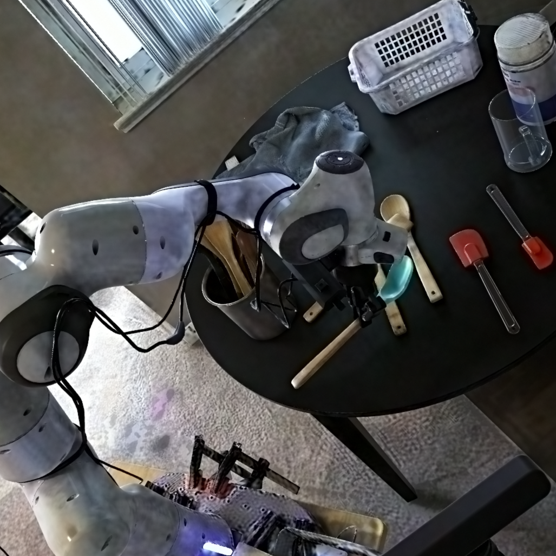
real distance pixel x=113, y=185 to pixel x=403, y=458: 1.18 metres
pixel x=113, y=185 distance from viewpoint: 2.16 metres
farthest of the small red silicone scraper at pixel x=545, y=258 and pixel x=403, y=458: pixel x=403, y=458
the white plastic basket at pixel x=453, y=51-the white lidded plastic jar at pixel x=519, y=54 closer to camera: the white lidded plastic jar
